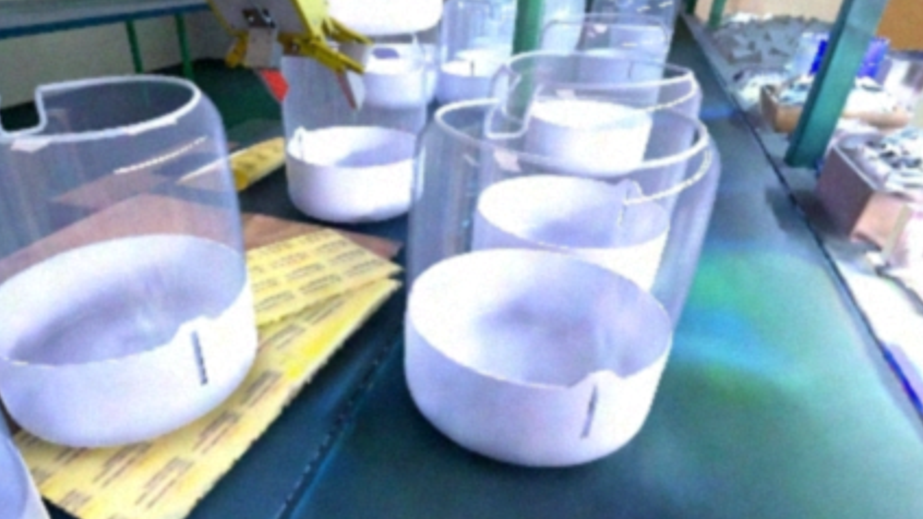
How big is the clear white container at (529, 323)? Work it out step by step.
Real size ≈ 24.9 cm
Opposite edges: (542, 466), (571, 96)
Apparent size = √((571 - 542)² + (466 - 96)²) = 371 px
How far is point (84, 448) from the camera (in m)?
0.368
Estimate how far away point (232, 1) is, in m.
0.479
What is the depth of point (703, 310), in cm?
52.0
